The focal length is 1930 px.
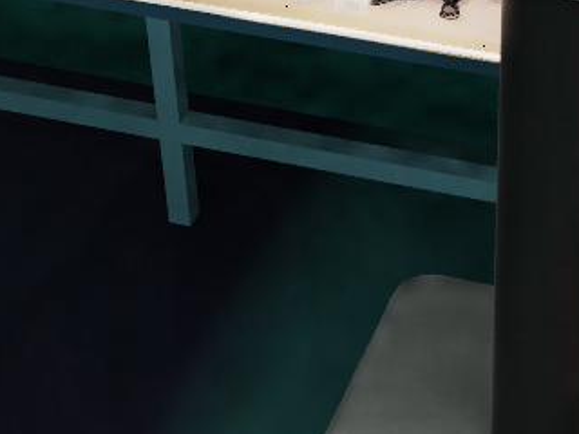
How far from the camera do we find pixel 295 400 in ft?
9.914

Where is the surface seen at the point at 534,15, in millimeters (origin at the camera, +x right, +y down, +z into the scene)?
(265, -218, 2091)

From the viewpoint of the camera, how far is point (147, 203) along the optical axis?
3.425 m

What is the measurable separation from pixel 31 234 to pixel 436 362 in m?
0.950

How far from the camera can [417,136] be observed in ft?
11.613

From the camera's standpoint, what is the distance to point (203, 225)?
3.370 meters

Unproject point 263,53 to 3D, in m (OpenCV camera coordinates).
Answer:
(-0.051, -0.318, 3.775)

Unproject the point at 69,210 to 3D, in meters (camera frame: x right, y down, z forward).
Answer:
(-0.387, -0.011, 3.419)

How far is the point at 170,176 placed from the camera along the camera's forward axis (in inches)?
130.39

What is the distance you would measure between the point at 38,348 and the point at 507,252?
3.518ft

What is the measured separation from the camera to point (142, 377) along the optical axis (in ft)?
10.106

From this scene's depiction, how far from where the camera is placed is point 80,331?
3.171 meters

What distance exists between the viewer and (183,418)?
300.3 cm

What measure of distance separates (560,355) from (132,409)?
86.6cm

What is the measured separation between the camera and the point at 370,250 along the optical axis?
329.6cm

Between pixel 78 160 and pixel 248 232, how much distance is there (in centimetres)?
38.5
